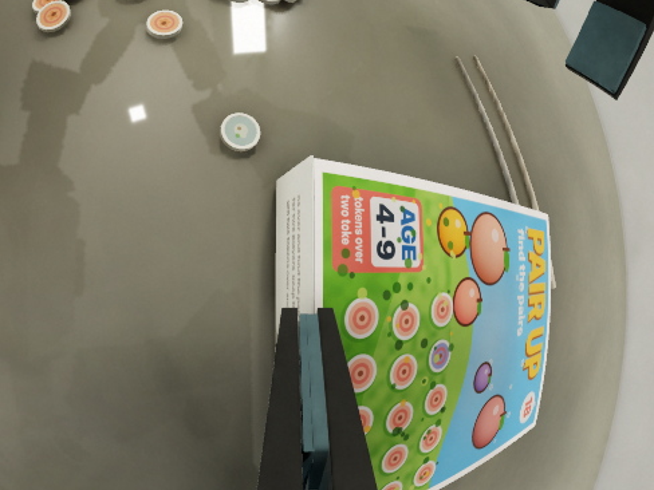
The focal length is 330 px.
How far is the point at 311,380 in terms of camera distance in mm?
65

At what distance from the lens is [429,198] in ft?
0.435

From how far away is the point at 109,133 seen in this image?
0.344 feet

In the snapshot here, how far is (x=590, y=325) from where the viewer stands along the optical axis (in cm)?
33.9

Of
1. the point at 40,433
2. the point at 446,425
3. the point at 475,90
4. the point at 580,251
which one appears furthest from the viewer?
the point at 580,251

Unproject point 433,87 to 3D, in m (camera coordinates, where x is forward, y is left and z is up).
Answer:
(0.198, -0.074, 0.106)

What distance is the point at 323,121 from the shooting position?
6.01 inches

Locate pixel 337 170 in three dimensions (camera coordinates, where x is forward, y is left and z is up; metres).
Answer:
(0.111, -0.004, 0.026)

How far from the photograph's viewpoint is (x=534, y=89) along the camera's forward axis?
29.7 cm

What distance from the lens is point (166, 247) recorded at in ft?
0.375

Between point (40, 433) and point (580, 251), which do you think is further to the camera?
point (580, 251)

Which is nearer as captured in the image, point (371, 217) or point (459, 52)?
point (371, 217)

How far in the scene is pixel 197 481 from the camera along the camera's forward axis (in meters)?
0.109

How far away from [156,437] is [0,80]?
171mm

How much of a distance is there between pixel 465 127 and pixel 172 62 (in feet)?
0.623

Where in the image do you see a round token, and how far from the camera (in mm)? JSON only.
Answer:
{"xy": [154, 26], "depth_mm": 111}

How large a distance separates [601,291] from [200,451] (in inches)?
20.97

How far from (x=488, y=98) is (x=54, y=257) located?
0.305m
